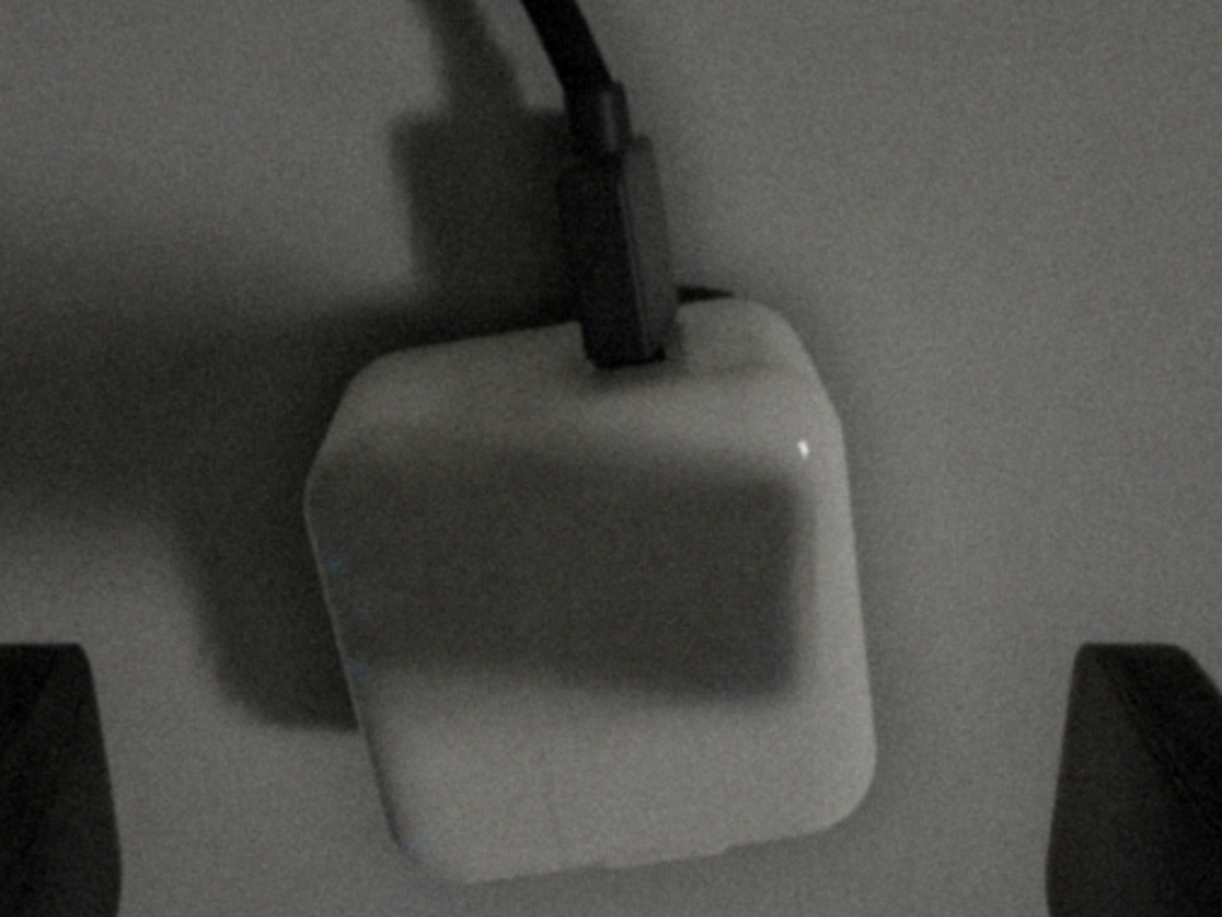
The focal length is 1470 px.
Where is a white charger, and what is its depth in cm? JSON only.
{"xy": [458, 506], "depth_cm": 11.7}
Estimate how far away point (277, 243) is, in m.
0.14
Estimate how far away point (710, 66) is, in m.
0.13
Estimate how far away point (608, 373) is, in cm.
12.1
